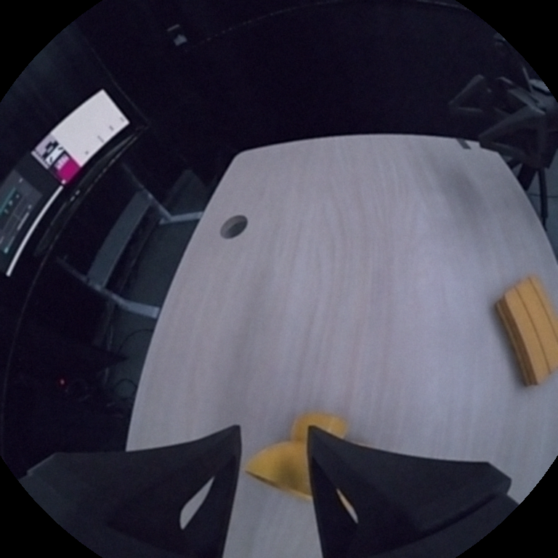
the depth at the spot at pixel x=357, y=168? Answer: approx. 13.1 inches
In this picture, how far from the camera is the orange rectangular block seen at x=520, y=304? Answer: approx. 5.4 inches
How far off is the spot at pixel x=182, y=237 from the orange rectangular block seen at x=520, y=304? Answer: approx. 63.6 inches
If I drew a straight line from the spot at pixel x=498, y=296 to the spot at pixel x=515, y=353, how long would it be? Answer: approx. 2.7 inches
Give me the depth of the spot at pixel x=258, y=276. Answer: approx. 11.4 inches
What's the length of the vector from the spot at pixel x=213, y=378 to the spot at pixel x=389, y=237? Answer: approx. 10.7 inches
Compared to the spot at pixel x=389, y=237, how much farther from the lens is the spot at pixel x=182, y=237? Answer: approx. 46.5 inches
